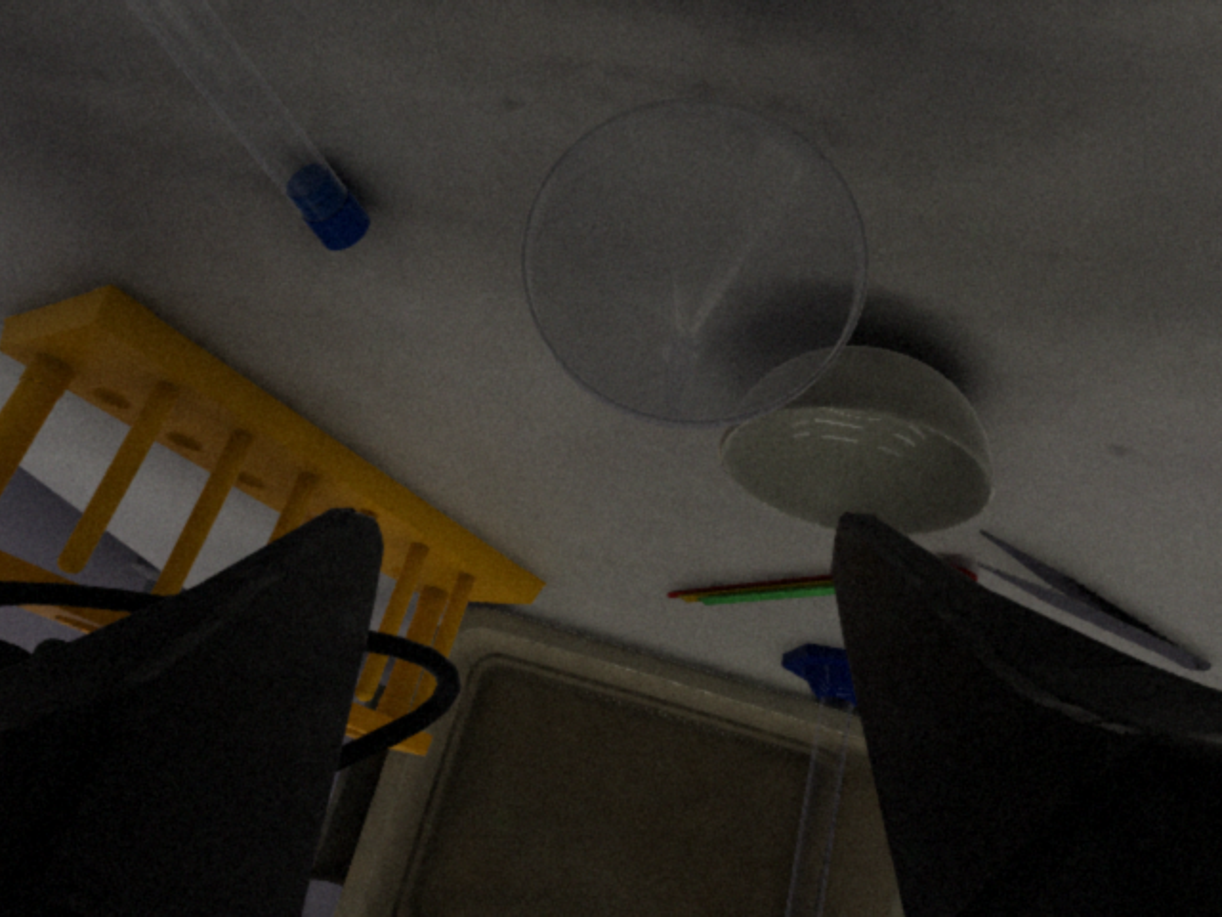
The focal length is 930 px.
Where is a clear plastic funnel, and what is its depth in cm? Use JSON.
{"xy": [657, 216], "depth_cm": 18.7}
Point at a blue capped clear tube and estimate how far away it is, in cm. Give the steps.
Pixel: (316, 197)
Opposite edges: (219, 116), (263, 80)
Size in pixels = sqrt((263 - 219)^2 + (116 - 80)^2) = 57 px
Physical size: about 1.2 cm
Depth = focal length * physical size / size in pixels = 930 * 1.2 / 57 = 19.6 cm
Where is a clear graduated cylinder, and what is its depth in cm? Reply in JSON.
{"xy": [818, 816], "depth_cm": 41.3}
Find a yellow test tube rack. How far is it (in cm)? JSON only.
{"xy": [115, 352], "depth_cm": 30.8}
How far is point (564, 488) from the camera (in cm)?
34.7
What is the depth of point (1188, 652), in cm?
32.8
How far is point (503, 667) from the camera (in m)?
0.644
